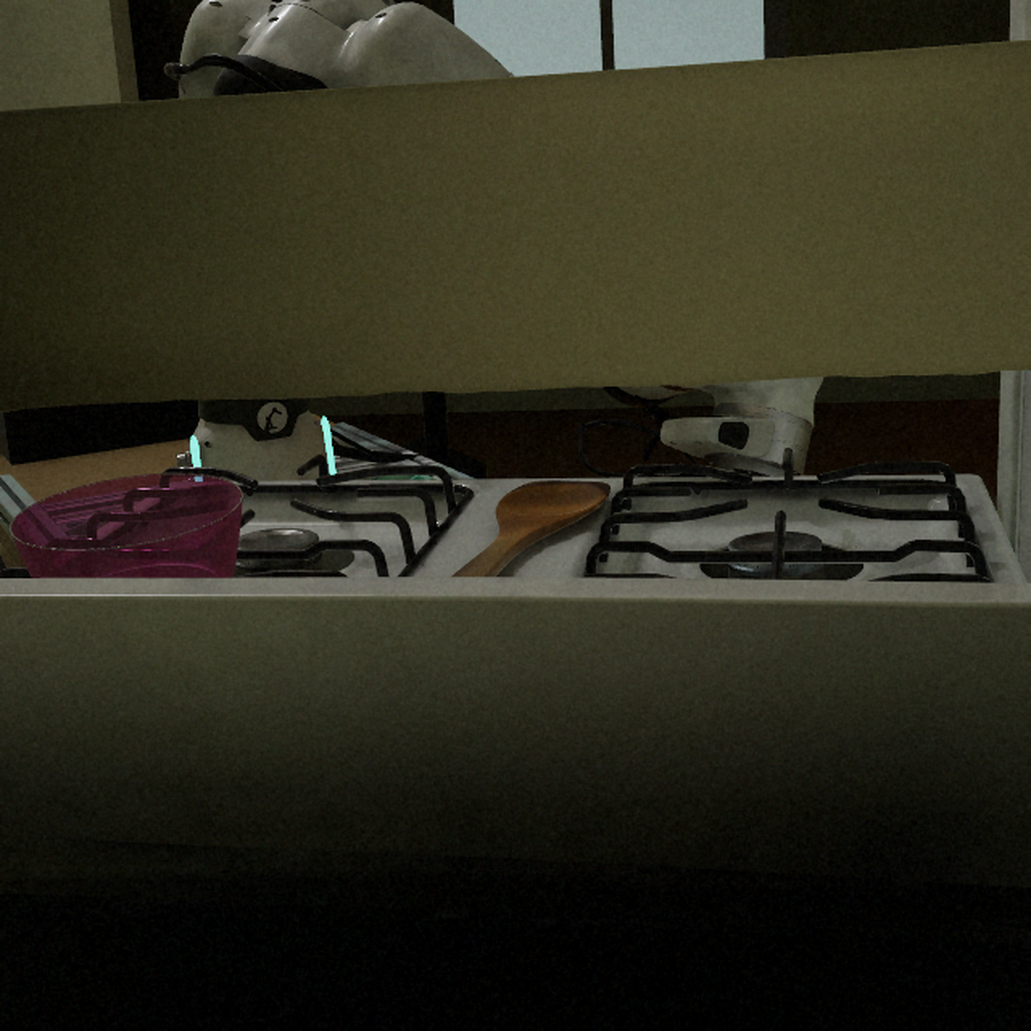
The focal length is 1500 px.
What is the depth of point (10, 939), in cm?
61.5
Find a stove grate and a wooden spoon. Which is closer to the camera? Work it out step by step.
Stove grate: at (980, 566), depth: about 80.6 cm
Wooden spoon: at (532, 506), depth: about 100.8 cm
Depths: 80.6 < 100.8
Closer to the camera: stove grate
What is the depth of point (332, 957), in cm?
58.8
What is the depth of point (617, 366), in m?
0.472
